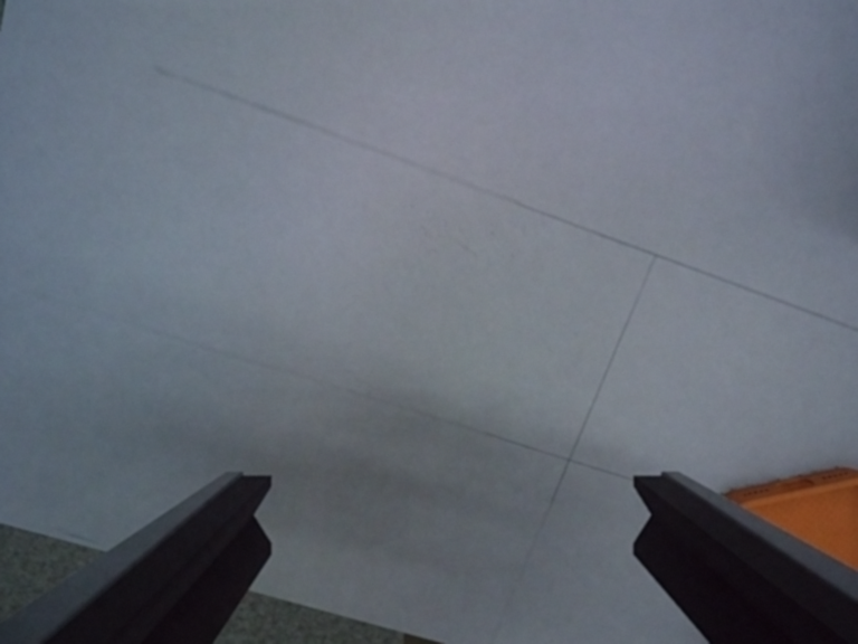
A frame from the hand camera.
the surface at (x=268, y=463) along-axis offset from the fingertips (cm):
5.6
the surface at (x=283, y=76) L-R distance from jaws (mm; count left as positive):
59
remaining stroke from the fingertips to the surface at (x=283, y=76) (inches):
1.3
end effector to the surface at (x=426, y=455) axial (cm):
5.8
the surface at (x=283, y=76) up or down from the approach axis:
up
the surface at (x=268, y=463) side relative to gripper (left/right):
left
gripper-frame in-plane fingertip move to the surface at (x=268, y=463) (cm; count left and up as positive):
7.4, -1.2
